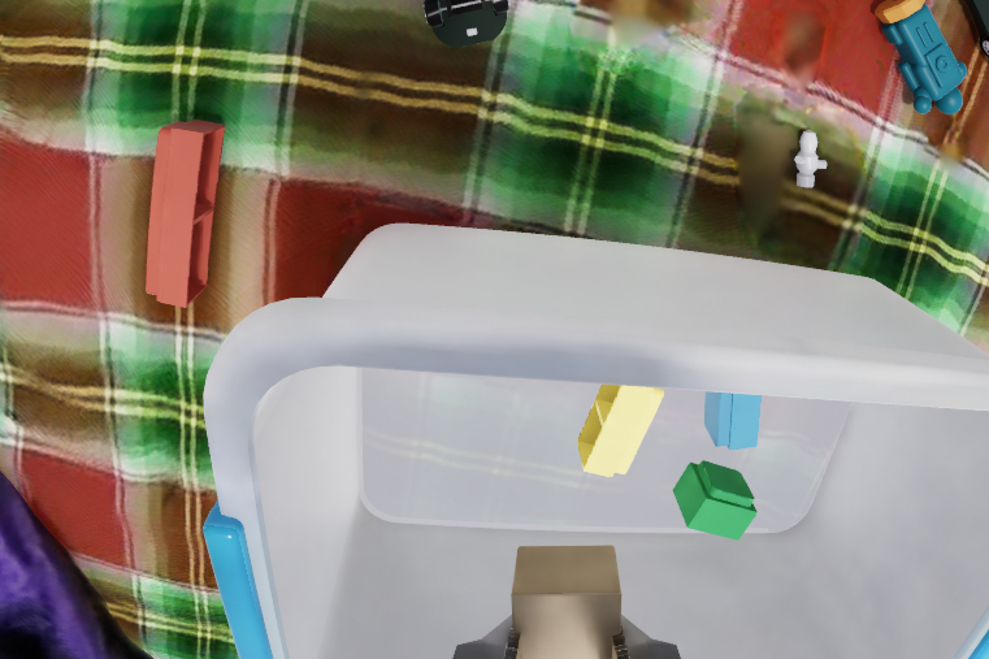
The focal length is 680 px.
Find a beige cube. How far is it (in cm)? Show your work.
Location: (571, 589)
Edge pixels: (512, 612), (621, 610)
Span in the image = sqrt((621 - 512)^2 + (612 - 610)^2) = 109 px
Actual span: about 2.6 cm
Depth = focal length * actual span / span in the image = 680 * 2.6 / 109 = 16.2 cm
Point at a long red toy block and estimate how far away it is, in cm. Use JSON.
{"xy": [178, 274], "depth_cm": 22.1}
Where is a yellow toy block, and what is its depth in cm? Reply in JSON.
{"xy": [607, 433], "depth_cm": 27.1}
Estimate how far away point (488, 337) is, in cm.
13.0
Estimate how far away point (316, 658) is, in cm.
21.3
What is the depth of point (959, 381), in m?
0.149
